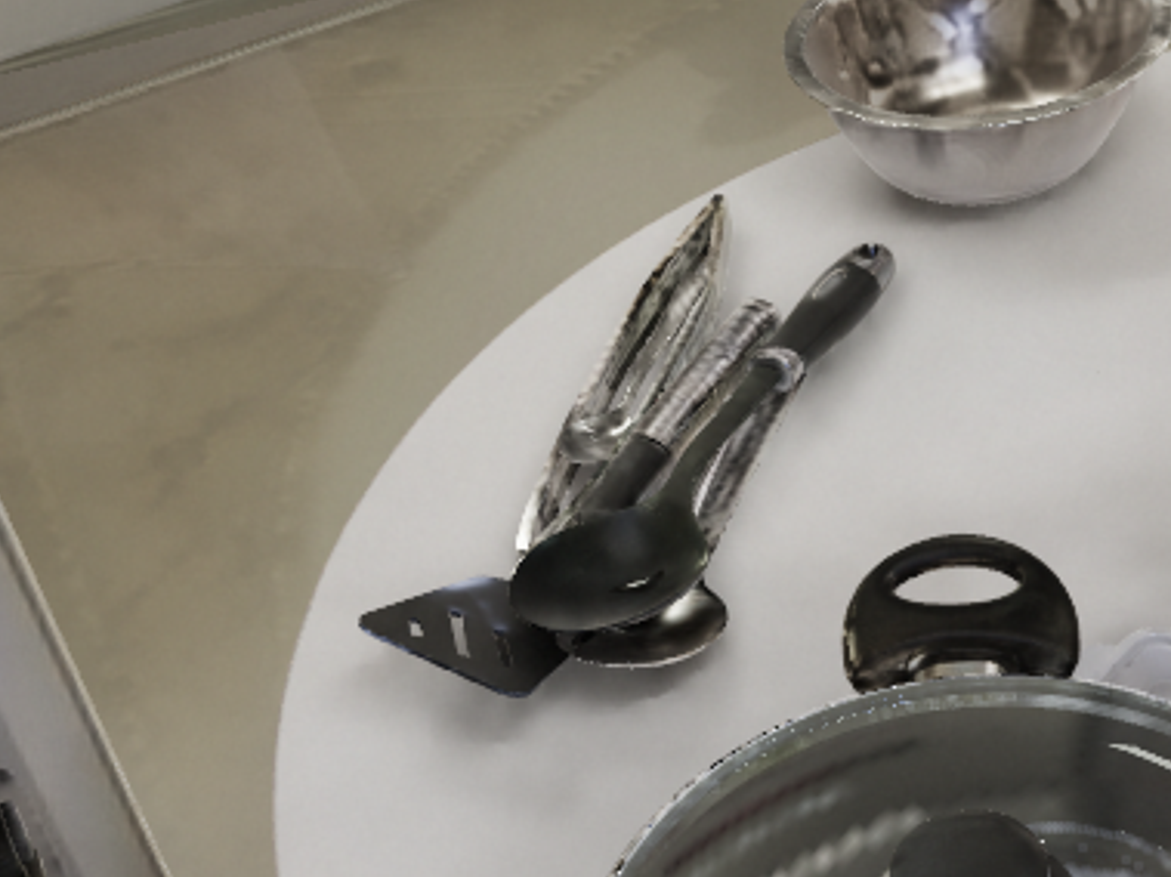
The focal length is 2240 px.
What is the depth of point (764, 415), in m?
1.06
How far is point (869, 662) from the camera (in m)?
0.78
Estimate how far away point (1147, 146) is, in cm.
118.8
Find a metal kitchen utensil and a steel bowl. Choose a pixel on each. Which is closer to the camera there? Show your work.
Metal kitchen utensil: pixel (591, 440), depth: about 104.7 cm
Steel bowl: pixel (999, 29), depth: about 123.3 cm
Compare the depths: 104.7 < 123.3
Closer to the camera: metal kitchen utensil
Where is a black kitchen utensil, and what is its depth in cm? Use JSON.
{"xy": [604, 563], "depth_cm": 98.1}
